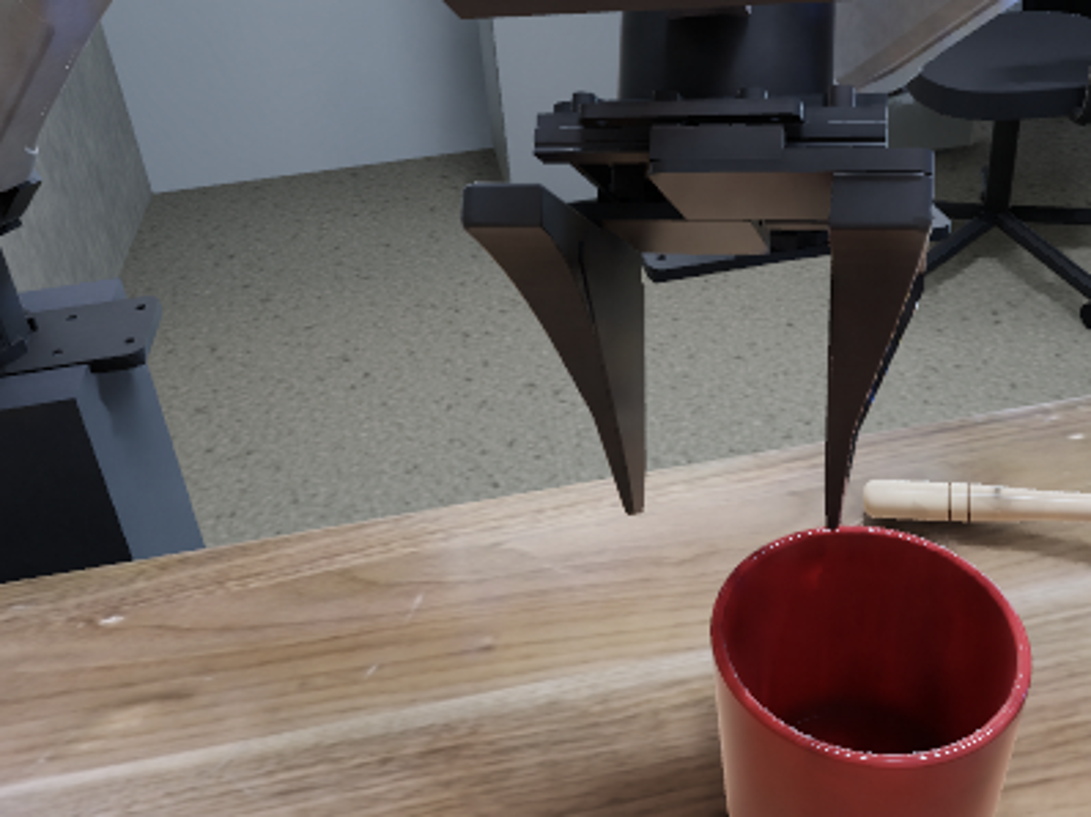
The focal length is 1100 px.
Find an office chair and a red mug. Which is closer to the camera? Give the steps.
Office chair: pixel (1075, 86), depth ≈ 197.5 cm
Red mug: pixel (810, 681), depth ≈ 37.6 cm
Comparison: 37.6 < 197.5
Closer to the camera: red mug
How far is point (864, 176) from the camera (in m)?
0.231
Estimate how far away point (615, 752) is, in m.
0.379
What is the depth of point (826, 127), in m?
0.241
